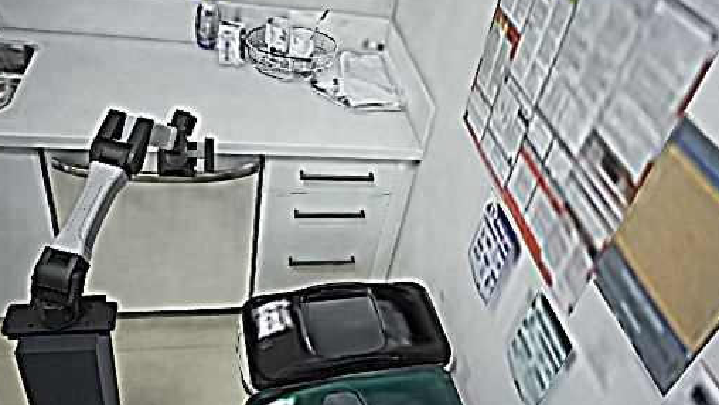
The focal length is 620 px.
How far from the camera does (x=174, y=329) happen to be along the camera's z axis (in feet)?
7.664

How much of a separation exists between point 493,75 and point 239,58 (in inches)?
40.33

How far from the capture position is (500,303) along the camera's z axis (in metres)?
1.422

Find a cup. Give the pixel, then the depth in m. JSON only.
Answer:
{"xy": [283, 29], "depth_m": 2.097}

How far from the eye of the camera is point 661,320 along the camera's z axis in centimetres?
90.0

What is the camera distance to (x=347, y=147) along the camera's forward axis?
6.229 ft

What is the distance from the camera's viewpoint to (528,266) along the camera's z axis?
50.95 inches

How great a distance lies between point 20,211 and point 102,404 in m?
0.819

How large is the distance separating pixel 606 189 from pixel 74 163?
1.426 metres

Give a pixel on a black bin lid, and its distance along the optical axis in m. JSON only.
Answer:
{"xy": [405, 315], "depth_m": 1.678}

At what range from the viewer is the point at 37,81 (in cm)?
189.6

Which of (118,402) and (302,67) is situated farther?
(302,67)

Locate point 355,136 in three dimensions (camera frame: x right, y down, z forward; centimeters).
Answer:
(-1.0, -20.8, 194.8)

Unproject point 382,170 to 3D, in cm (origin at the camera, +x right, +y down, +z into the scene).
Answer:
(7.7, -10.5, 202.0)

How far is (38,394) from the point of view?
128.7 cm

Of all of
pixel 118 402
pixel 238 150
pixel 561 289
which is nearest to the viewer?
pixel 561 289

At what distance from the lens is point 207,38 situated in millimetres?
2191

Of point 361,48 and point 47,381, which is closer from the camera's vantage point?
point 47,381

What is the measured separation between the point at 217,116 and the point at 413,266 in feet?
2.593
